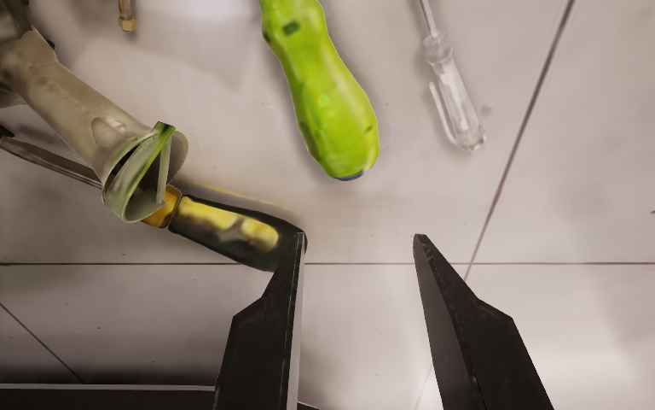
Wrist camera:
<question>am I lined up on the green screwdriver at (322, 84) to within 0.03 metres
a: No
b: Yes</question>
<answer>b</answer>
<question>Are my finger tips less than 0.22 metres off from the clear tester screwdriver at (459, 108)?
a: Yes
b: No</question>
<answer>a</answer>
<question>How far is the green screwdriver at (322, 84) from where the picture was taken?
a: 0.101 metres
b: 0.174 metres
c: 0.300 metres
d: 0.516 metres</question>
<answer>b</answer>
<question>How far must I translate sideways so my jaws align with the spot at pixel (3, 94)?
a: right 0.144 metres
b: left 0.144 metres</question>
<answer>b</answer>
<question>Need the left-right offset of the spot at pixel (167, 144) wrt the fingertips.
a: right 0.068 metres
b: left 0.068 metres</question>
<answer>b</answer>
